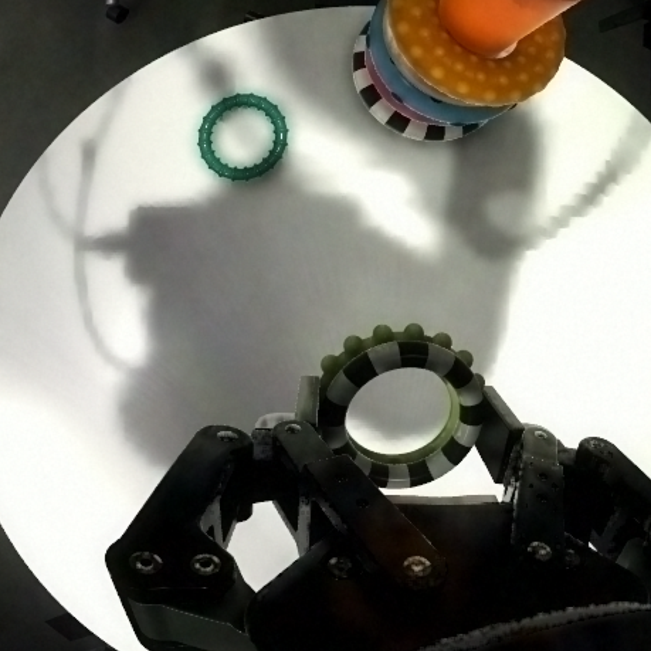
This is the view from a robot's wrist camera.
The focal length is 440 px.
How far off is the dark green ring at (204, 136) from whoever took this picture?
11 inches.

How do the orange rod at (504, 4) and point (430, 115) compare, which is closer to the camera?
The orange rod at (504, 4).

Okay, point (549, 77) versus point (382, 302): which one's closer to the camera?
Point (549, 77).

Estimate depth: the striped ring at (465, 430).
6 inches.

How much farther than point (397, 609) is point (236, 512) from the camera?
2 inches.

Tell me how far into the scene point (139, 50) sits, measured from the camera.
44 inches.

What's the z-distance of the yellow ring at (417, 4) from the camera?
6 inches.

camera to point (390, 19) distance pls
6 inches.

